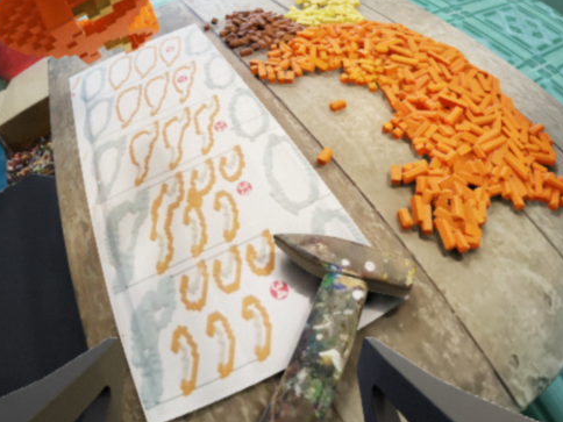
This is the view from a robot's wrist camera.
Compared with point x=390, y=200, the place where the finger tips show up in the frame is lower.
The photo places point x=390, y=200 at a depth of 27 cm.
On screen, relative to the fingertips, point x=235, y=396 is lower.
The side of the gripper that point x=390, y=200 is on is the right.
